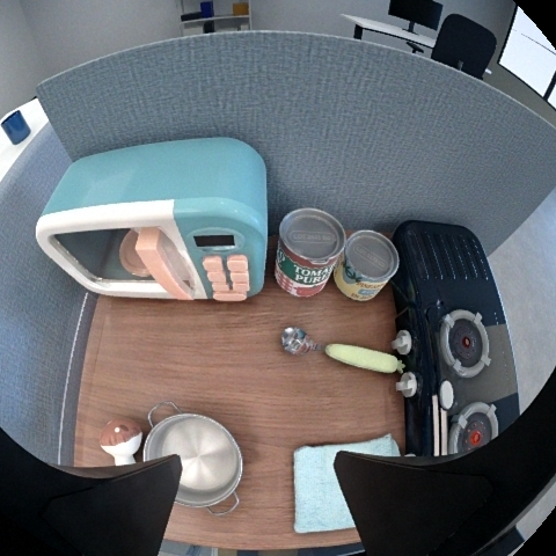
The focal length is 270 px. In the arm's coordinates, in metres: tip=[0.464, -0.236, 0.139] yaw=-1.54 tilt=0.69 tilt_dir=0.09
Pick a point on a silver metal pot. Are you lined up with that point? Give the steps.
Silver metal pot: at (200, 448)
Going straight down, the gripper lands at: (258, 431)
Gap right in the image ≈ -0.060 m
Gap up in the image ≈ -0.020 m
Image right, in the arm's axes = (cos(yaw), sin(yaw)) = (cos(-1.54), sin(-1.54)) = (0.031, -1.000)
Image up, in the arm's axes = (-sin(yaw), cos(yaw)) = (1.000, 0.031)
Move = gap right * image right + gap up * image up = -0.060 * (0.031, -1.000) + (-0.020) * (1.000, 0.031) = (-0.022, 0.059) m
New position = tip + move = (0.464, -0.236) + (-0.022, 0.059) = (0.442, -0.177) m
Length of the move = sqrt((-0.022)^2 + 0.059^2) = 0.063 m
Lined up (within 0.02 m)? 0.063 >= 0.02, so no
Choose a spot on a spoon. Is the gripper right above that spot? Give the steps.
Spoon: at (298, 344)
Going straight down, the gripper lands at: (258, 431)
Gap right in the image ≈ 0.045 m
Gap up in the image ≈ 0.095 m
Image right, in the arm's axes = (cos(yaw), sin(yaw)) = (cos(-1.54), sin(-1.54)) = (0.031, -1.000)
Image up, in the arm's axes = (-sin(yaw), cos(yaw)) = (1.000, 0.031)
Move = gap right * image right + gap up * image up = 0.045 * (0.031, -1.000) + 0.095 * (1.000, 0.031) = (0.096, -0.042) m
New position = tip + move = (0.464, -0.236) + (0.096, -0.042) = (0.560, -0.278) m
Length of the move = sqrt(0.096^2 + (-0.042)^2) = 0.105 m
Lined up (within 0.02 m)? 0.105 >= 0.02, so no
